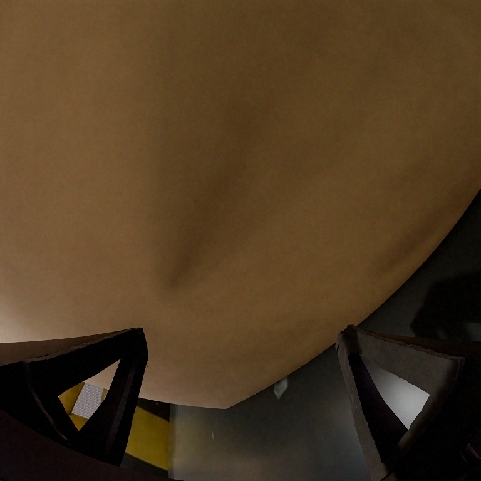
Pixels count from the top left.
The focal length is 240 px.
Q: Relative to the TCP, is pixel (384, 268) off to the right? Return a boolean.
A: true
Q: Relative to the TCP, is pixel (222, 354) off to the right? Return a boolean.
A: false
Q: Relative to the TCP, is pixel (291, 374) off to the right? Return a boolean.
A: true
Q: How big a vertical shift, in the gripper's own frame, aims the gripper at pixel (222, 354)?
A: down by 39 mm
Q: From the wrist camera's point of view, how high or low is pixel (291, 374) relative to the gripper's aim?
A: down by 84 mm
Q: Camera frame question: should the TCP go up or down to point at pixel (384, 268)?
A: up
Q: How far does the hand have to reach forward to get level with pixel (384, 268)?
A: 9 mm
